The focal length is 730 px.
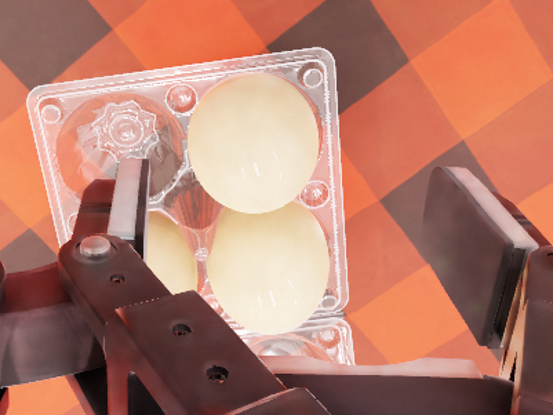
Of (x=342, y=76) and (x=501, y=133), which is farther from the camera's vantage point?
(x=501, y=133)

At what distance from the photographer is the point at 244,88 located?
0.236 m

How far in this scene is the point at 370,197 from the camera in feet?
1.009

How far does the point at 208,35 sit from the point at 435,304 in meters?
0.158

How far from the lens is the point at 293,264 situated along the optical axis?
0.246m

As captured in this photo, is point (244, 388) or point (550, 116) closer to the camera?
point (244, 388)

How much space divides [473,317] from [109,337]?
0.077m

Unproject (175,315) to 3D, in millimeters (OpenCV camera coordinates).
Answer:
(-13, 14, 95)

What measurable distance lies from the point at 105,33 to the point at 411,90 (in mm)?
119

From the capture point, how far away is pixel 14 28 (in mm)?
255

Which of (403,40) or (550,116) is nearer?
(403,40)

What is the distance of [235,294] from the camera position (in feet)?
0.809

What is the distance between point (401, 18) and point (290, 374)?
0.206 m

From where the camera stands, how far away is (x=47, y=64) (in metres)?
0.263

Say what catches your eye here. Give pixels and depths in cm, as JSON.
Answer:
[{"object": "egg", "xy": [255, 164], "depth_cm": 22.1}]

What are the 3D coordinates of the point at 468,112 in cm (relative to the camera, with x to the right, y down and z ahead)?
(7.4, -3.8, 29.6)

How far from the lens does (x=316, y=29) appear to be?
0.272 metres

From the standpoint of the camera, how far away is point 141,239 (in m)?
0.125
